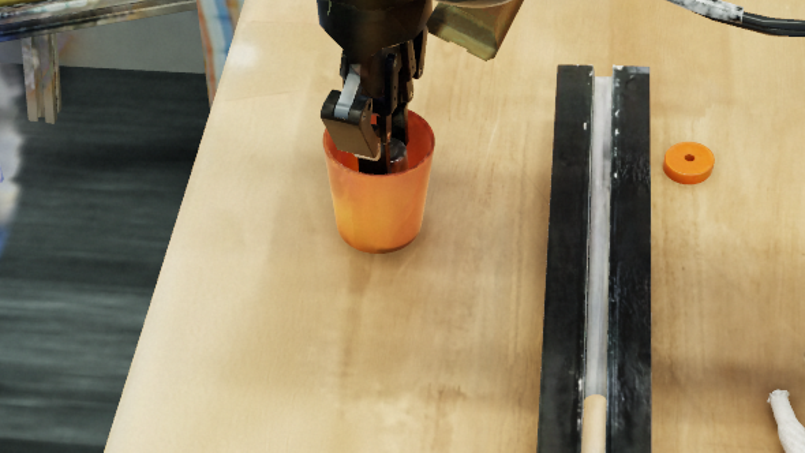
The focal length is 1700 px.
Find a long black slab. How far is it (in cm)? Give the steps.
Pixel: (586, 306)
Opposite edges: (547, 258), (650, 258)
Size in pixels = 650 − 547 = 103 px
Physical size ≈ 6.7 cm
Distance from the camera = focal length × physical size ÷ size in pixels = 1700 × 6.7 ÷ 103 = 110.6 cm
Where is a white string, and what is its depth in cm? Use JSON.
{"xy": [792, 434], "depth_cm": 105.5}
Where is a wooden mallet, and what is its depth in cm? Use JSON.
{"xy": [591, 410], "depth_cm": 101.9}
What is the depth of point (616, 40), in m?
1.361
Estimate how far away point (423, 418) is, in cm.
109.7
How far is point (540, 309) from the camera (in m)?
1.160
